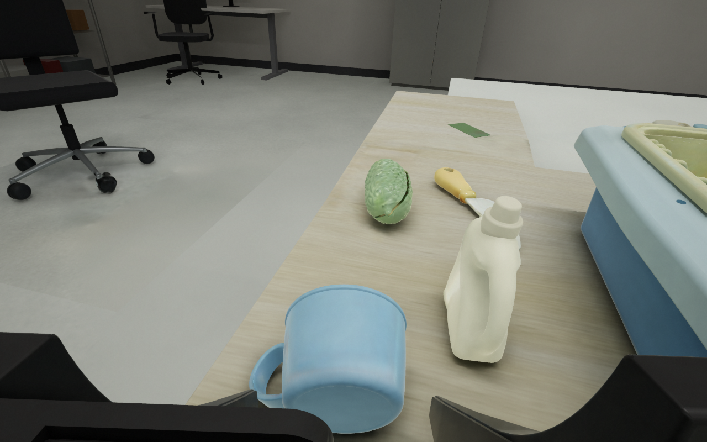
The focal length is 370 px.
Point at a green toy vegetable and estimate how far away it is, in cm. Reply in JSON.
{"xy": [394, 198], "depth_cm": 29.2}
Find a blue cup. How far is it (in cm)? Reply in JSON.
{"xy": [332, 366], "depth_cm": 13.6}
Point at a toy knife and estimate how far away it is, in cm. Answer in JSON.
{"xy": [453, 181], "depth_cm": 36.1}
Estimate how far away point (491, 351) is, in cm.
18.0
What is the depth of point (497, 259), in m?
0.17
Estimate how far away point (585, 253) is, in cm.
29.0
